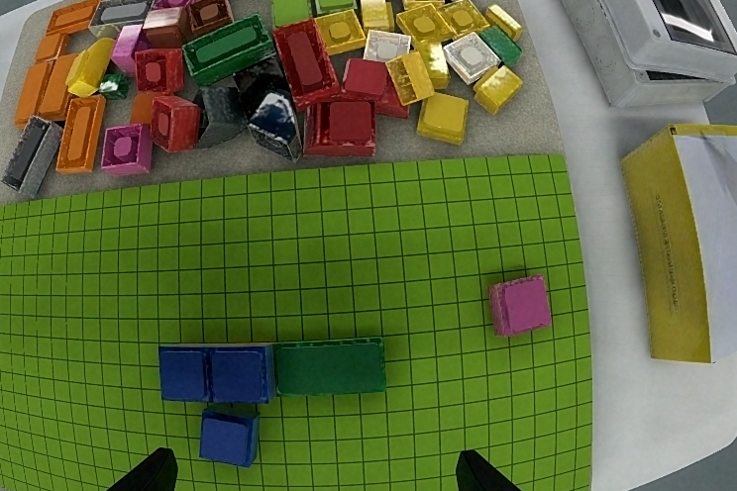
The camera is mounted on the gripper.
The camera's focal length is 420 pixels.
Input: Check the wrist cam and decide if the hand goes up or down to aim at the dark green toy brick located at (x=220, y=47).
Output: I'd say up.
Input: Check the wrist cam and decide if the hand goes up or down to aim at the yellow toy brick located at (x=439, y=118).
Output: I'd say up.
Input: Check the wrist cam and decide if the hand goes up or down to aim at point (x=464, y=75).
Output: I'd say up.
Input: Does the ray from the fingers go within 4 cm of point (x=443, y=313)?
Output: No.
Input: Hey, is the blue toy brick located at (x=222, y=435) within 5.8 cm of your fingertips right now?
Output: No.
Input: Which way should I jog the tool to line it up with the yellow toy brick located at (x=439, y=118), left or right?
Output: Right, that's it.
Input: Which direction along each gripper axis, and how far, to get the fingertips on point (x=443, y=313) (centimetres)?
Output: The TCP reaches point (x=443, y=313) after a tool-frame translation of 7.5 cm to the right, 1.9 cm down and 13.6 cm forward.
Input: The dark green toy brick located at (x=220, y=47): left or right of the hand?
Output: Left, I think.
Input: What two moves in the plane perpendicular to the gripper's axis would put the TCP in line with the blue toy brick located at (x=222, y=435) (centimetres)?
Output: Move the gripper 5.7 cm to the left and 7.6 cm down.
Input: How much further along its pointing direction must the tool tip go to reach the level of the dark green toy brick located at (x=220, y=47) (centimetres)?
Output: 22.0 cm in the pointing direction.
